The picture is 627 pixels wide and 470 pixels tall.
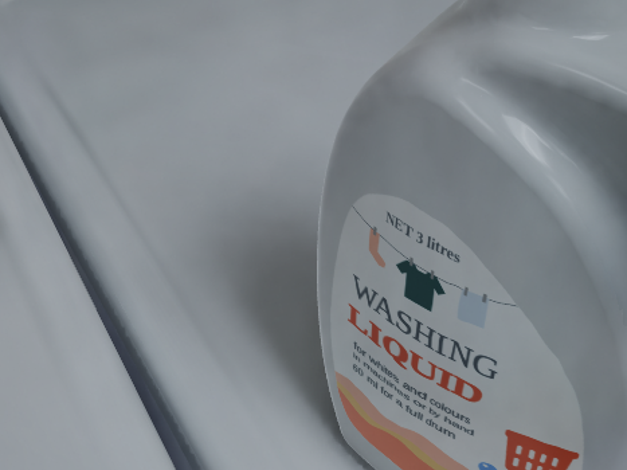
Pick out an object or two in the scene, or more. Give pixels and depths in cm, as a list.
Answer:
- white laundry detergent bottle (576,254): 28.3 cm

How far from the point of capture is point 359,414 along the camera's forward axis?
1.355 ft

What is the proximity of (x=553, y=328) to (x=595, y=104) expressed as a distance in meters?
0.082

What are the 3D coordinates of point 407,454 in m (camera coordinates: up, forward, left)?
(-0.096, 0.399, -0.041)

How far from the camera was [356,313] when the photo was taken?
372mm

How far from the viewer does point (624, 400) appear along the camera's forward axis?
31.5 centimetres

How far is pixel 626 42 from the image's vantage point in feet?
0.860

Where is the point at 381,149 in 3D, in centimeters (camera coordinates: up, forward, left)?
(2.9, 31.1, -2.3)

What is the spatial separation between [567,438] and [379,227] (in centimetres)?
10.5

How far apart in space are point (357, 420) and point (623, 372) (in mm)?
145

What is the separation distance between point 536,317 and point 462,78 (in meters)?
0.085

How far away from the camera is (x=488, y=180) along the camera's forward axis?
0.284 m

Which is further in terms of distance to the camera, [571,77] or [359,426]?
[359,426]

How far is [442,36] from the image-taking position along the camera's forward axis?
28.8 centimetres

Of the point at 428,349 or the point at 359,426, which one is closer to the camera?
the point at 428,349

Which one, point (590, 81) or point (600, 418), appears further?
point (600, 418)

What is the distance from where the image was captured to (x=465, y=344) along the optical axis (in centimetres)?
33.2

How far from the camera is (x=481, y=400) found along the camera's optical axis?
13.60 inches
